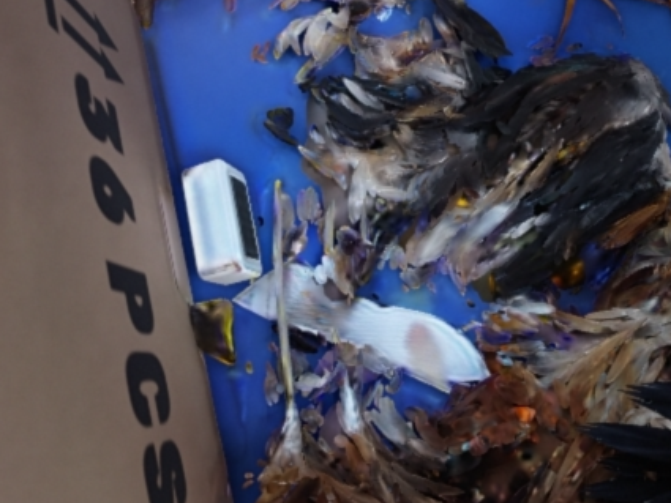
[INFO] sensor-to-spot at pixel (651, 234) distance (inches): 17.3
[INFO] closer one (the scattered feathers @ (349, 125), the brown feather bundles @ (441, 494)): brown feather bundles
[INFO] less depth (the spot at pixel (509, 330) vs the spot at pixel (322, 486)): spot at pixel (322, 486)
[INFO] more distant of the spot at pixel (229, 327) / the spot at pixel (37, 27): spot at pixel (229, 327)
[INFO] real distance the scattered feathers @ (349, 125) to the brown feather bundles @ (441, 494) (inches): 11.2
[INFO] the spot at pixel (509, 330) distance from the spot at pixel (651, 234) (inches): 5.1
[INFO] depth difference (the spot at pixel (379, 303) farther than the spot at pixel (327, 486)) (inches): 3.5
